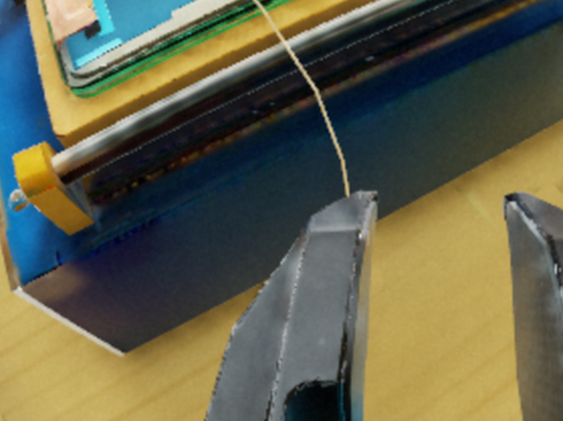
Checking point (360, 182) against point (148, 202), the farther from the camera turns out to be point (360, 182).
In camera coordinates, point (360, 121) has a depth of 19.6 centimeters.
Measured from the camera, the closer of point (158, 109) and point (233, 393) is point (233, 393).
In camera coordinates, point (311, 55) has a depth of 18.1 centimeters.
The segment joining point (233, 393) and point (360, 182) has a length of 16.6 centimeters.
